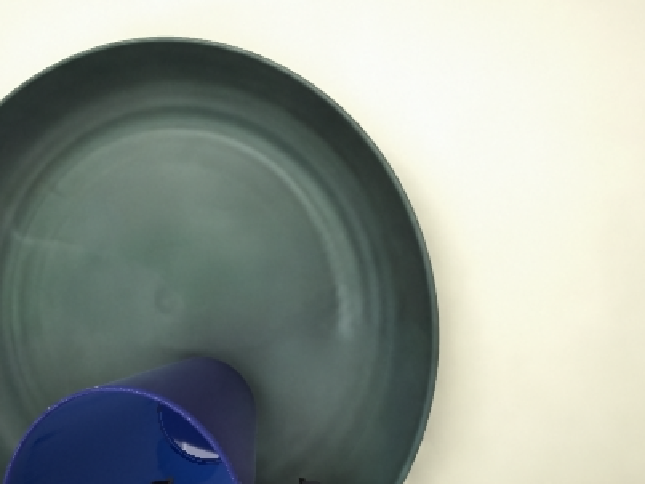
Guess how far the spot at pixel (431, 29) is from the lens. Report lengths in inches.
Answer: 7.7 in
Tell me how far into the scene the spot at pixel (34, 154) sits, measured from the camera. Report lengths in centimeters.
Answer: 18.5 cm
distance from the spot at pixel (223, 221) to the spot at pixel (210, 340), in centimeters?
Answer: 5.9 cm
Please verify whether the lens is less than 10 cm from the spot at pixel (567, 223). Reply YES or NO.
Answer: NO
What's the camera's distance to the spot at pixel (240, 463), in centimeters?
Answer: 11.8 cm
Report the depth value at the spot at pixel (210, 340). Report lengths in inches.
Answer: 7.5 in
